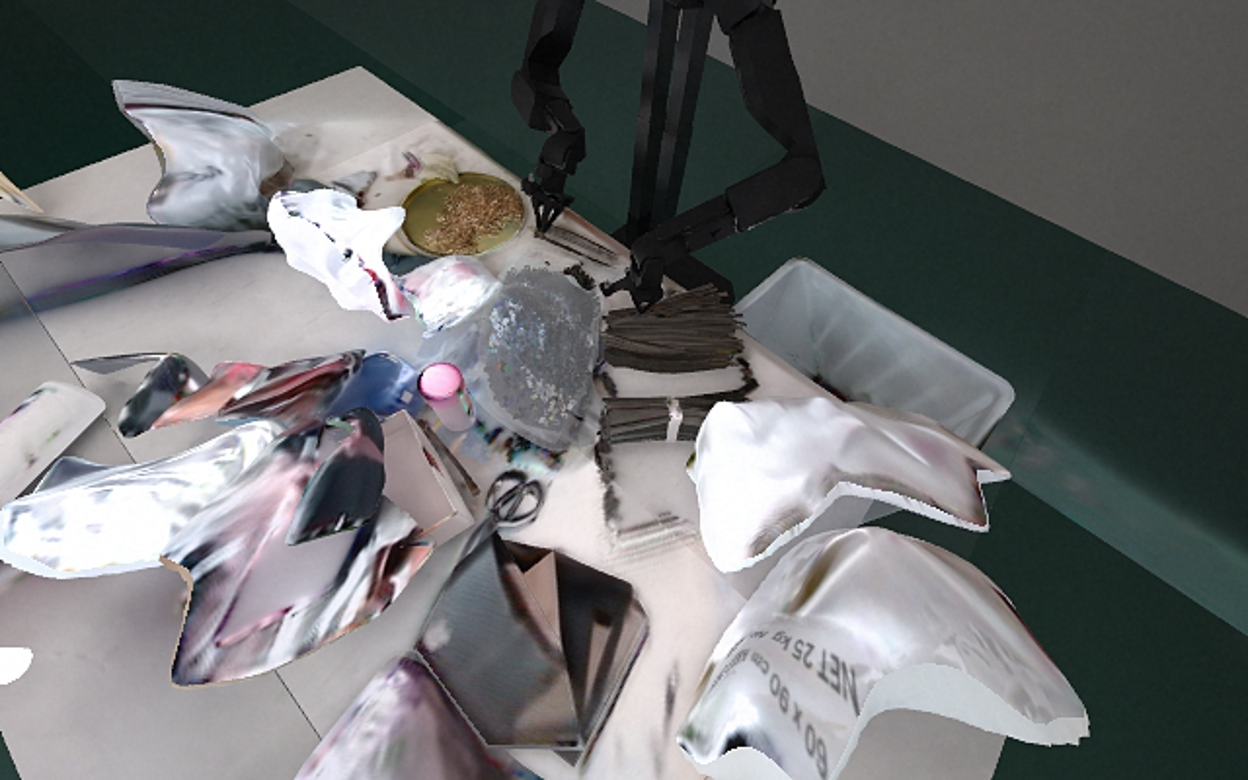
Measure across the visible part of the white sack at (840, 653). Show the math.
Physical size ~ 46.9 cm
Opposite edges: (702, 674), (1027, 626)
Size in pixels = sqrt((1027 - 702)**2 + (674 - 626)**2) = 329 px
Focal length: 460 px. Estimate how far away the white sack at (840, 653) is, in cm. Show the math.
Distance = focal length * physical size / size in pixels = 460 * 46.9 / 329 = 65.6 cm
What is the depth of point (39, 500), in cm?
64.5
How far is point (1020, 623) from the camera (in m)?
0.662
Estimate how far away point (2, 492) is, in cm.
79.2
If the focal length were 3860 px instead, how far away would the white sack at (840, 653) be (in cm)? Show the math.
Distance = focal length * physical size / size in pixels = 3860 * 46.9 / 329 = 550.3 cm
